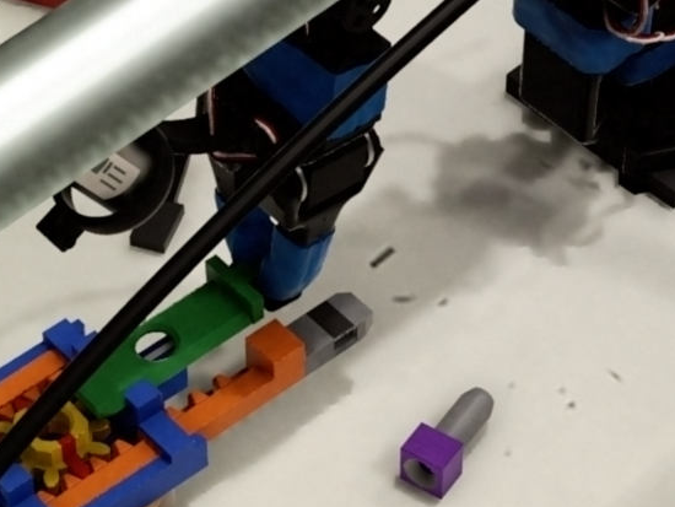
The estimated depth of the green bar at [208, 319] from the camera is 123 cm.
The estimated depth of the bushing at [451, 436] from the camera is 125 cm.
The estimated depth of the rack at [271, 348] from the camera is 123 cm.
The estimated depth of pixel [395, 388] from the camera is 128 cm.
The estimated depth of pixel [145, 163] from the camera is 112 cm.
The estimated depth of pixel [125, 39] from the camera is 52 cm.
Of pixel [43, 394] and pixel [322, 505], the one sitting further away is pixel [322, 505].
